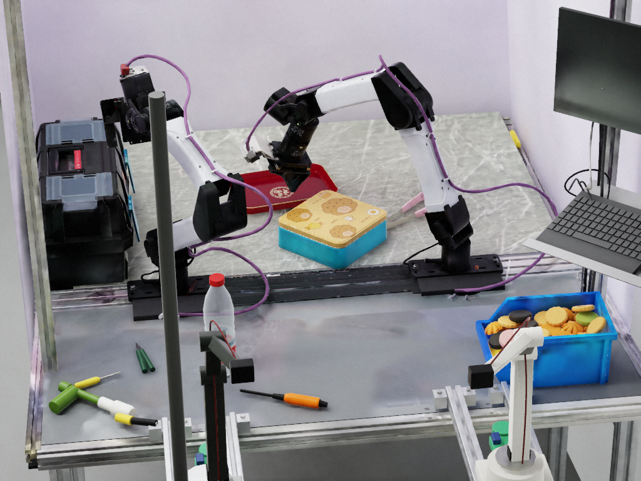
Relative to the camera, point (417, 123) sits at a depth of 3.77 m.
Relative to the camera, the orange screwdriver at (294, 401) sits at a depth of 3.50 m.
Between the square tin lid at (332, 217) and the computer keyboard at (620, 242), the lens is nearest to the computer keyboard.
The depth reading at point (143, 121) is 3.62 m.
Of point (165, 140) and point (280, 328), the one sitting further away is point (280, 328).
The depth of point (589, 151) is 3.50 m.
